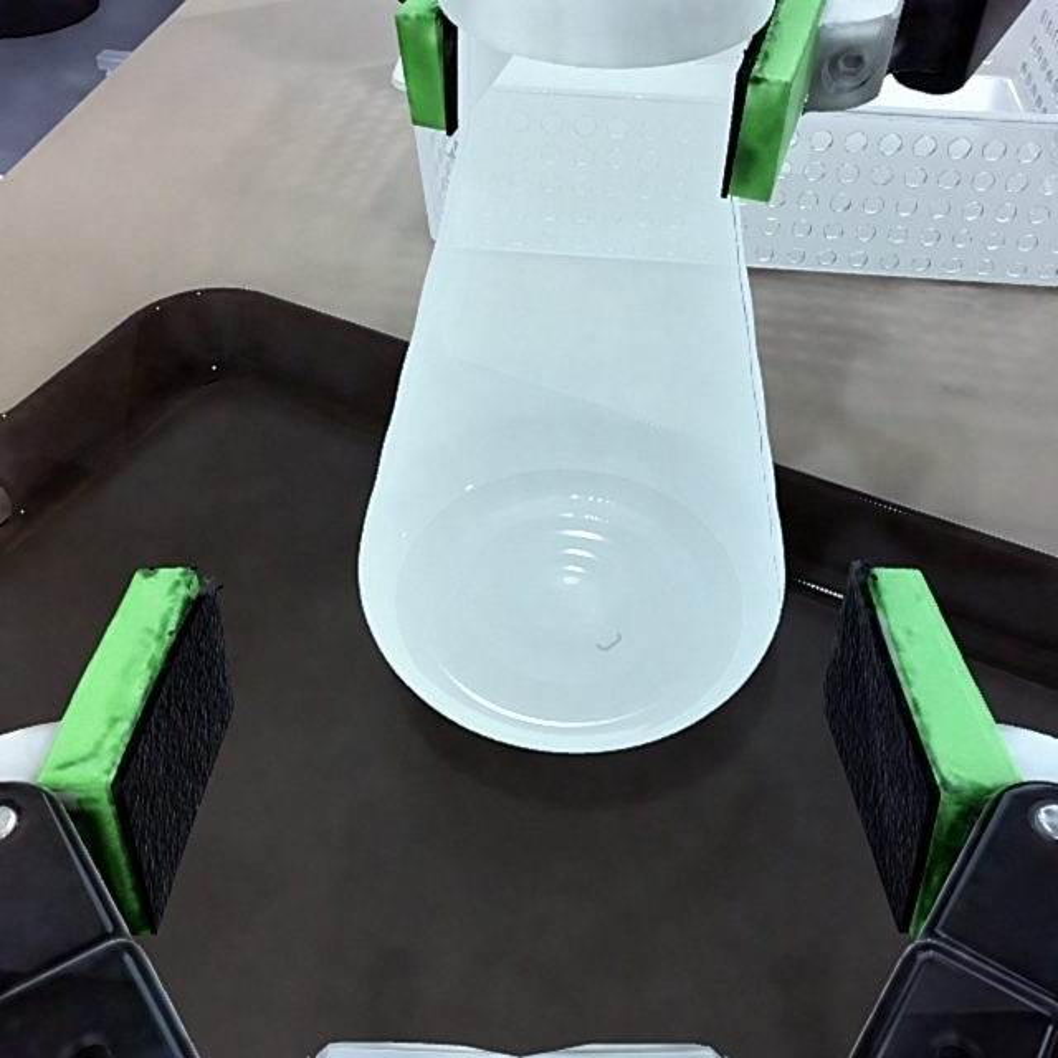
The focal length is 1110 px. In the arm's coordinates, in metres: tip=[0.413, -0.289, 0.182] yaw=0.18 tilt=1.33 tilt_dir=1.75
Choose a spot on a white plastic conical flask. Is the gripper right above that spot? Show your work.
White plastic conical flask: pixel (595, 485)
Where the gripper would land: (526, 973)
Offset right in the picture ≈ 0.012 m
Offset up in the picture ≈ 0.051 m
Picture right, in the arm's axes = (cos(yaw), sin(yaw)) = (cos(0.18), sin(0.18)) = (0.984, 0.179)
Picture up, in the arm's axes = (-sin(yaw), cos(yaw)) = (-0.179, 0.984)
Move = offset right × picture right + offset up × picture up = 0.012 × (0.984, 0.179) + 0.051 × (-0.179, 0.984) = (0.003, 0.052) m
New position = tip + move = (0.413, -0.289) + (0.003, 0.052) = (0.416, -0.237) m
Length of the move = √(0.003² + 0.052²) = 0.052 m
Lined up (within 0.02 m)? 0.052 ≥ 0.02, so no
